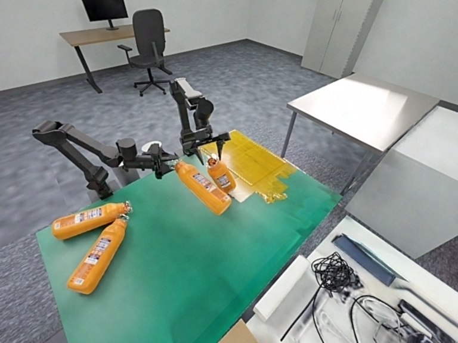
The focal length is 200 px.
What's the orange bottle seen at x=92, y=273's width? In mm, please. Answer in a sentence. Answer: It measures about 90 millimeters.
